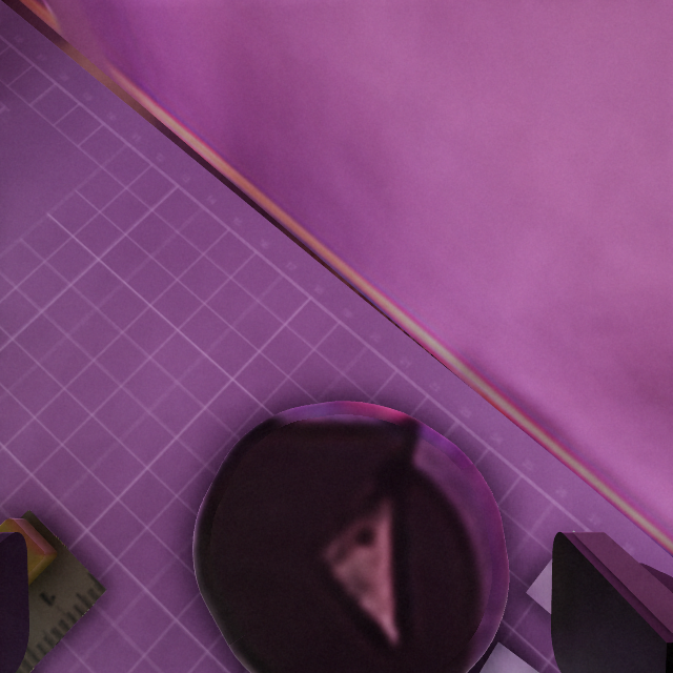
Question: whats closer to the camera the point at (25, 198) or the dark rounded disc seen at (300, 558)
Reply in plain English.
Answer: Going with the dark rounded disc seen at (300, 558).

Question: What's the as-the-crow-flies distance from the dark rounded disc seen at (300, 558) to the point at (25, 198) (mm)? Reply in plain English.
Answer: Around 124 mm.

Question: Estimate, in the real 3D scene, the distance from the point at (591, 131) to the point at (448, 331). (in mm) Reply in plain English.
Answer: They're about 79 mm apart.

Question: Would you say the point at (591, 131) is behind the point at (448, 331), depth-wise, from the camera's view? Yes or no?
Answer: no

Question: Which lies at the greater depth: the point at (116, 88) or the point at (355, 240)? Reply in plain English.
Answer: It would be the point at (116, 88).

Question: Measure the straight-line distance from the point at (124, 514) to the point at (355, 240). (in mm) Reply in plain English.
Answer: The distance is about 86 mm.

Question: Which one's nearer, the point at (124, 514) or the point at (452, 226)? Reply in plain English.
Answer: The point at (452, 226), by the look of it.

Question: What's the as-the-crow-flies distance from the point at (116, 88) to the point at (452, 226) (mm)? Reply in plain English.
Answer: Straight line: 126 mm.

